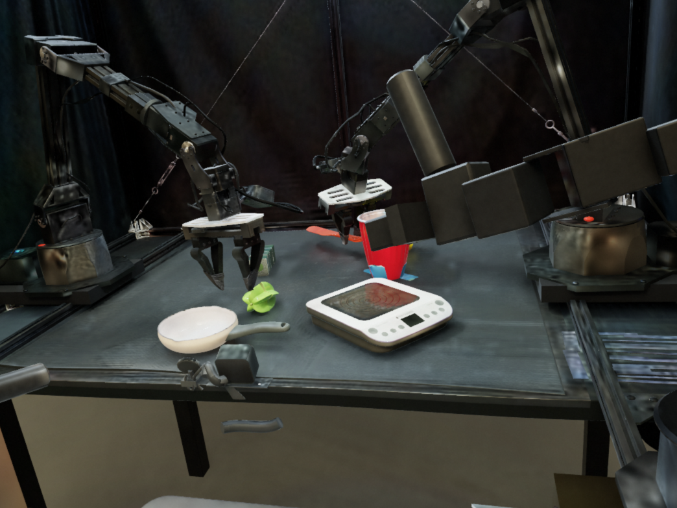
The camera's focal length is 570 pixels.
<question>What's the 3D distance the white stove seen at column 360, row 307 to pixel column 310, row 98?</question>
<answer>Somewhere around 0.689 m.</answer>
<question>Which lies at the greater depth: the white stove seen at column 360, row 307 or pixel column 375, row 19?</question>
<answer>It would be pixel column 375, row 19.</answer>
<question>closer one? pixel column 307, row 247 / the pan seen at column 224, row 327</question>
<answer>The closer one is the pan seen at column 224, row 327.</answer>
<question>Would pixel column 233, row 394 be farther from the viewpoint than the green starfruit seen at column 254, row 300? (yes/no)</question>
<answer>No.</answer>
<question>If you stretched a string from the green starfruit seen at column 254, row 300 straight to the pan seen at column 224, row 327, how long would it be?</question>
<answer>Roughly 0.070 m in a straight line.</answer>
